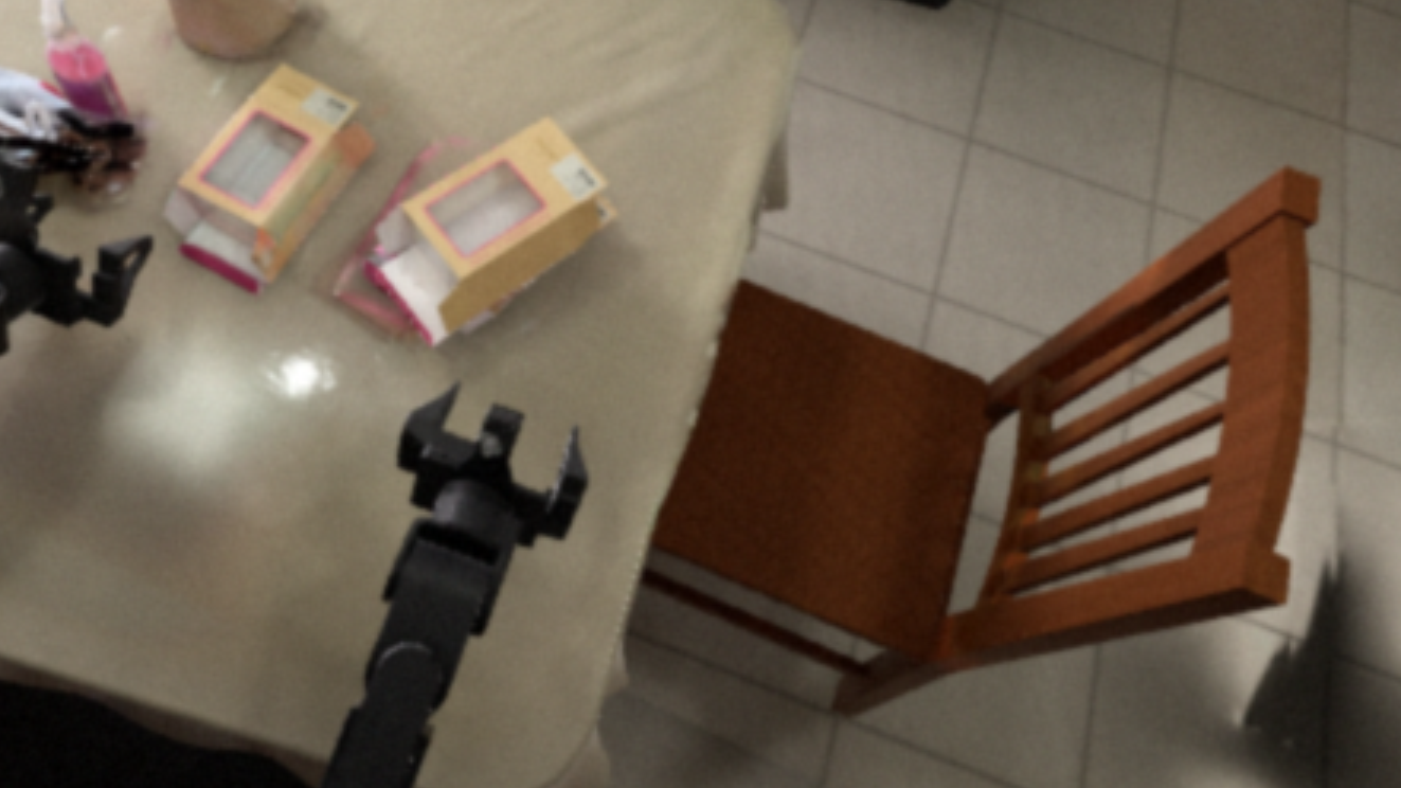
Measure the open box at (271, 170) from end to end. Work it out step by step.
Real size: about 21.3 cm
Endpoints: (200, 263), (333, 92)
Size in pixels = sqrt((333 - 200)^2 + (263 - 92)^2) = 217 px
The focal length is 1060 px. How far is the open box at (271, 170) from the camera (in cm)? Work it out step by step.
Distance = focal length * real size / size in pixels = 1060 * 21.3 / 217 = 104.0 cm
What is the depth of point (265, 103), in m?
1.043
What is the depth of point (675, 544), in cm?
128.1
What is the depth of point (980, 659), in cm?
114.7
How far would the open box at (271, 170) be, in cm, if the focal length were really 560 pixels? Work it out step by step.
Distance = focal length * real size / size in pixels = 560 * 21.3 / 217 = 55.0 cm
